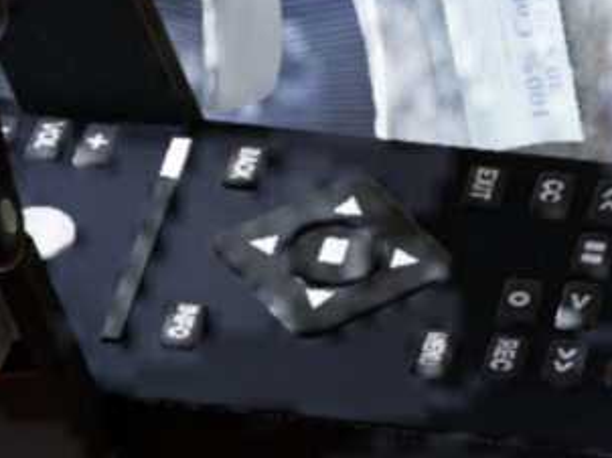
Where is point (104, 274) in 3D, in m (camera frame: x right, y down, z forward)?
(-0.025, 0.006, 0.639)

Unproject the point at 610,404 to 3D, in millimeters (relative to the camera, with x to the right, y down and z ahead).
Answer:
(37, 21, 616)

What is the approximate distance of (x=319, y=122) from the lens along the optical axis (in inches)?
40.67

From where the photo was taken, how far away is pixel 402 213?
644 mm

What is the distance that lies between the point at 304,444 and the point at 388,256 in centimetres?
3.0

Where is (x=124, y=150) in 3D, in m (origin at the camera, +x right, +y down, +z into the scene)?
(-0.023, -0.010, 0.657)

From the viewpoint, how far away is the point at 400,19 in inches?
37.89

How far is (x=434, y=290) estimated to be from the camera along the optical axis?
0.634 meters

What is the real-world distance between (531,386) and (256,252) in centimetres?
4.2

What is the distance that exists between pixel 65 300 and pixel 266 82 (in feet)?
1.231

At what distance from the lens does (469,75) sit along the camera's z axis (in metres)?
0.962

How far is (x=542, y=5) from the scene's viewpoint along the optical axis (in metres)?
0.968

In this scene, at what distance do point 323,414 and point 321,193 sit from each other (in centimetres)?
4.0

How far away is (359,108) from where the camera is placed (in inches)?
40.83

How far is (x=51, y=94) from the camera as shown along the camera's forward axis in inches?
26.02

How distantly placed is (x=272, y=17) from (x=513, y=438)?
0.410m

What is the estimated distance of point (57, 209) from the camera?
2.129 feet
